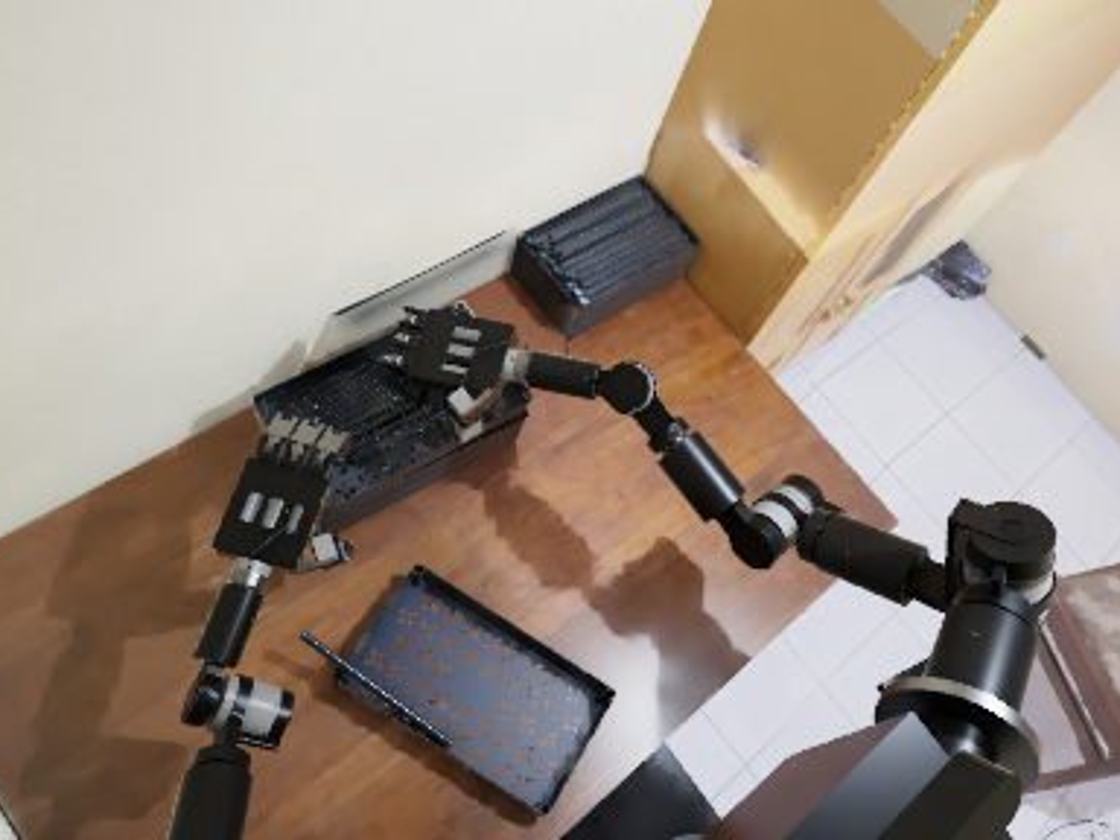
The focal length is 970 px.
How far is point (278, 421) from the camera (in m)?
1.247
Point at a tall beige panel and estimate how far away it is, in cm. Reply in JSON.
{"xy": [1004, 94], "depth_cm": 157.4}
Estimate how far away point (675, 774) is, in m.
1.790
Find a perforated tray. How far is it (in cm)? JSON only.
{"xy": [415, 581], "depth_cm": 142.7}
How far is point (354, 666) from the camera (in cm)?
136.7
